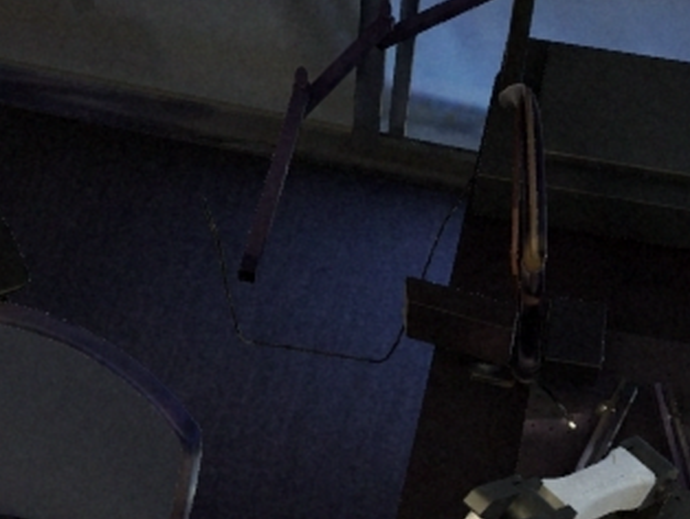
**I want to know how far the chair @ <80, 443> is from the camera. Use feet. Format: JSON**
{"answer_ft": 8.4}

**Who's farther from the camera here, the dark rectangular box @ <576, 210> or the point at <293, 275>? Format: JSON**
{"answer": "point at <293, 275>"}

**How far is the point at <280, 214> from where the picture was taken? Use feet. Format: JSON**
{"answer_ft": 12.4}

**Please determine whether the point at <453, 390> is closer to the camera than the point at <168, 269>. Format: JSON**
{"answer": true}

**how far away is the point at <337, 370> from the camera in this shot
Use feet. Format: JSON**
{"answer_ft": 11.5}

**Is the camera more than 6.8 ft away from the point at <220, 286>? Format: JSON**
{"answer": true}

**Measure the straight-line distance from the chair @ <80, 443> to the dark rectangular box @ <576, 210>. Use feet. Format: JSON**
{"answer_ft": 2.7}

